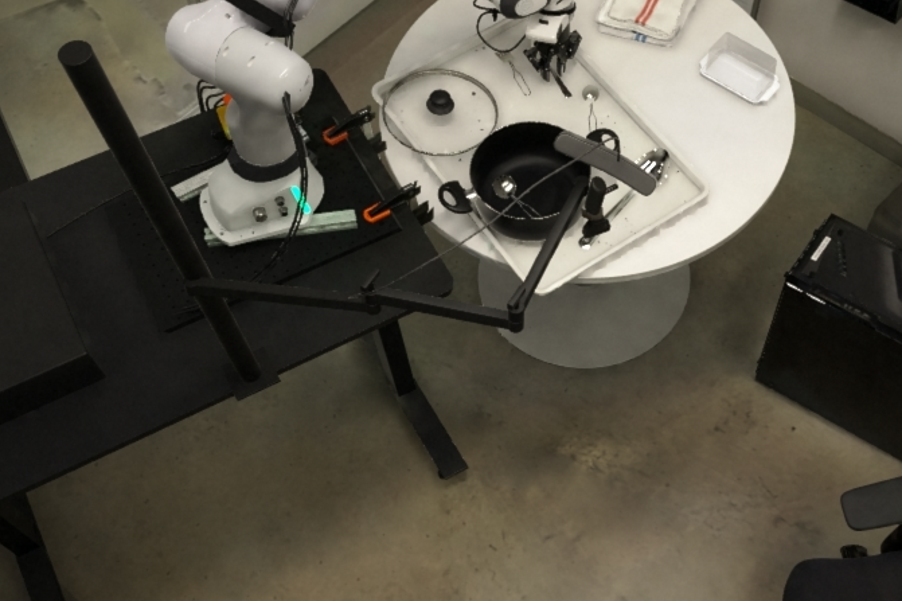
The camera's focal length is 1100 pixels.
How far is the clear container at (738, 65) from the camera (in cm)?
246.0
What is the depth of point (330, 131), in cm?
212.0
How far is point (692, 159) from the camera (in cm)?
234.1
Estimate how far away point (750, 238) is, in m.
3.11
